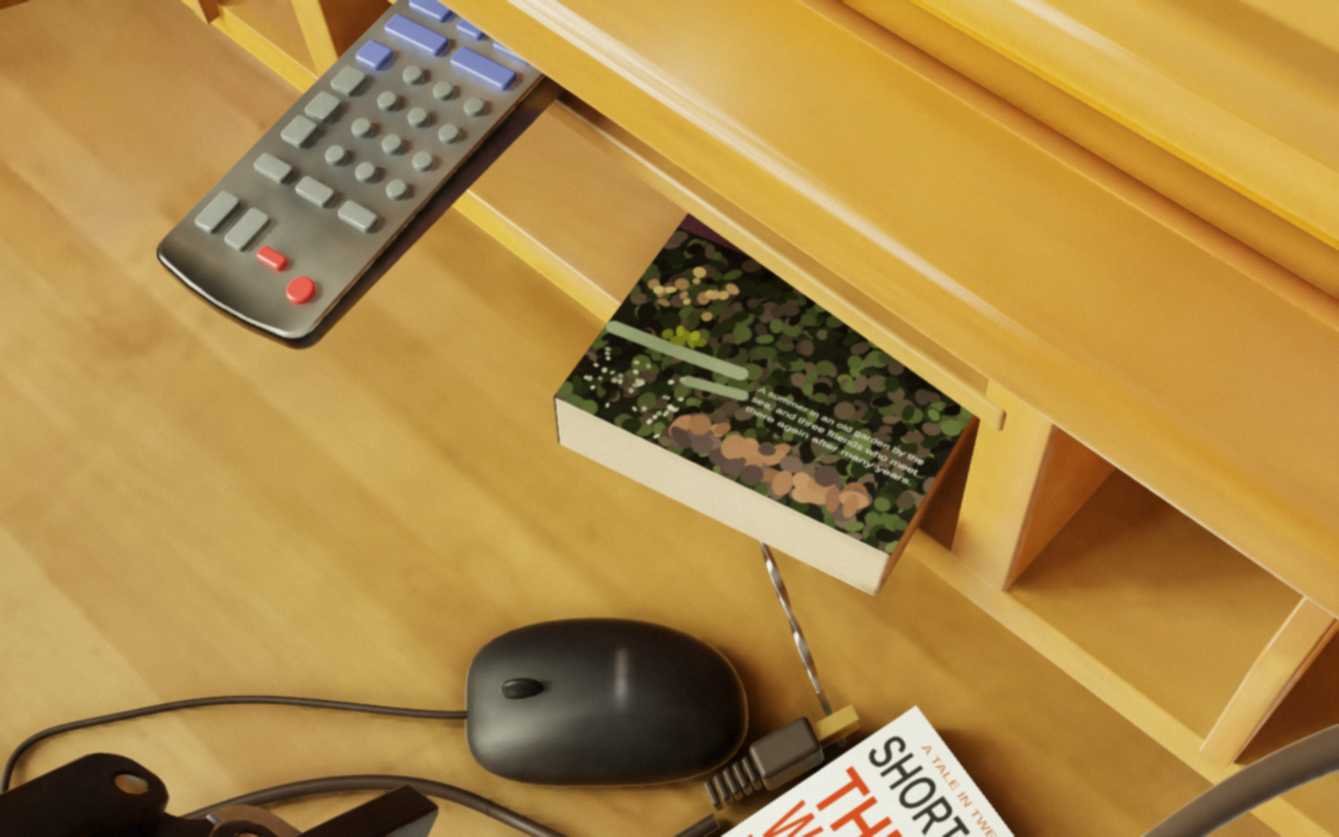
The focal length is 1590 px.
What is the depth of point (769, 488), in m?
0.416
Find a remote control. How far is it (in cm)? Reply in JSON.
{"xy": [389, 97], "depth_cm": 39.8}
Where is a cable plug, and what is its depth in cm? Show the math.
Location: (776, 760)
Endpoints: (757, 769), (856, 714)
Apparent size = sqrt((856 - 757)^2 + (769 - 714)^2) = 113 px
Real size ≈ 3.9 cm
Depth = focal length * real size / apparent size = 1590 * 3.9 / 113 = 54.9 cm
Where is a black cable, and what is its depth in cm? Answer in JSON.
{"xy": [1247, 786], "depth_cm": 23.6}
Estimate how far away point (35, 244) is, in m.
0.714
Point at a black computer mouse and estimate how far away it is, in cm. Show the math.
Location: (638, 720)
Endpoints: (465, 702), (746, 702)
Apparent size = 746 - 465 = 281 px
Real size ≈ 10.2 cm
Depth = focal length * real size / apparent size = 1590 * 10.2 / 281 = 57.7 cm
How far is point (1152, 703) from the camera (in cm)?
40.8
